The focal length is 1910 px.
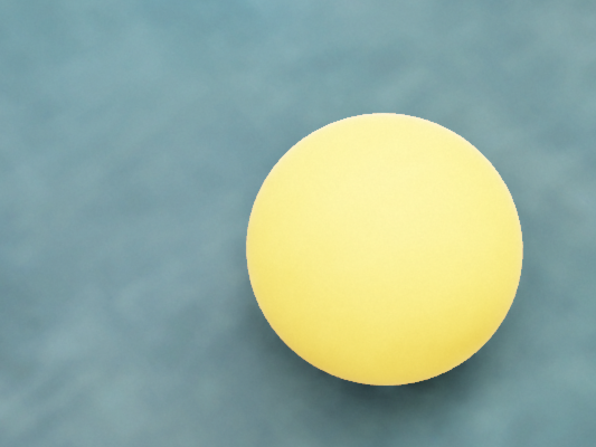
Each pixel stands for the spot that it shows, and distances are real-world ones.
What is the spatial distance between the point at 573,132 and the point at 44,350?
115 mm

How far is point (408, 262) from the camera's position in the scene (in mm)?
321

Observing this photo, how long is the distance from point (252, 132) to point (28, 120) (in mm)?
46

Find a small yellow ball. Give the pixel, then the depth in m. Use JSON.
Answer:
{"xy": [349, 220], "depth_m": 0.322}

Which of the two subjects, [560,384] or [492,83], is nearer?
[560,384]

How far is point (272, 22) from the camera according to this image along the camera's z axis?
402mm

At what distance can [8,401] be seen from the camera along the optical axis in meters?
0.356

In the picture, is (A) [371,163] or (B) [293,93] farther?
(B) [293,93]

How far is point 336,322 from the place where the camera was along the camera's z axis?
0.326m

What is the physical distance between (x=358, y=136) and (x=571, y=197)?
0.066 meters

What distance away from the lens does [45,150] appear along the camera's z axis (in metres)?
0.385

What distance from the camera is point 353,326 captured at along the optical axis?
32.5 cm

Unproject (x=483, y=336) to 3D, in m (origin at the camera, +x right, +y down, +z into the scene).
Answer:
(0.033, 0.020, 0.337)

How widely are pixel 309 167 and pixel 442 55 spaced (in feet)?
0.254

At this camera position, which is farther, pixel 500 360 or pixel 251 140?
pixel 251 140

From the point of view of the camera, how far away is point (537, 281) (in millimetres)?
370

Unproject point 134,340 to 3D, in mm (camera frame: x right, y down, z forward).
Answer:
(-31, 22, 363)

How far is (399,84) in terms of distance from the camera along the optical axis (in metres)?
0.394
